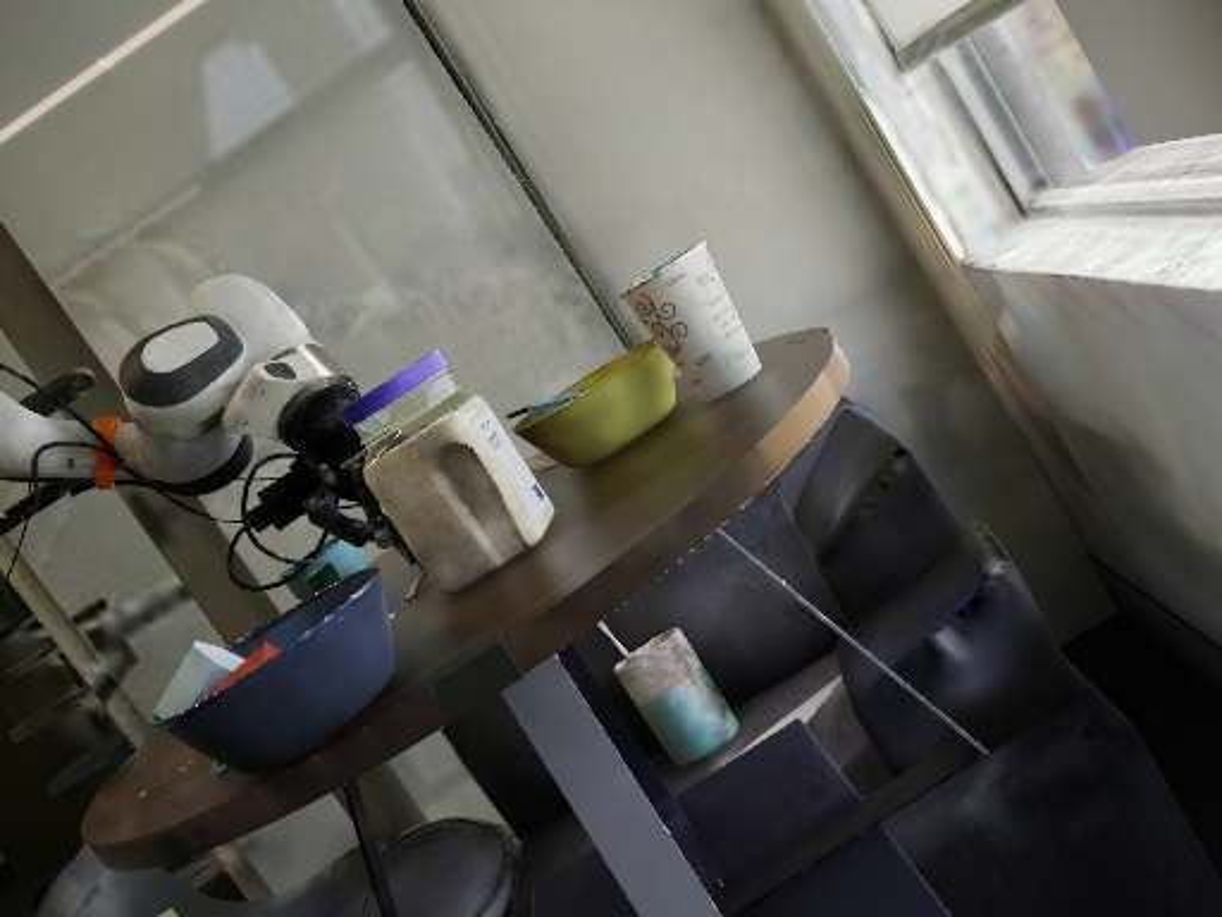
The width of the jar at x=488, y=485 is 11.6 centimetres.
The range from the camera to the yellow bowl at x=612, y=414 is 113.6 centimetres.
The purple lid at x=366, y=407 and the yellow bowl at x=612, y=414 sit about 26.2 centimetres from each other.
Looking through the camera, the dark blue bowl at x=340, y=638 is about 77.6 centimetres away.
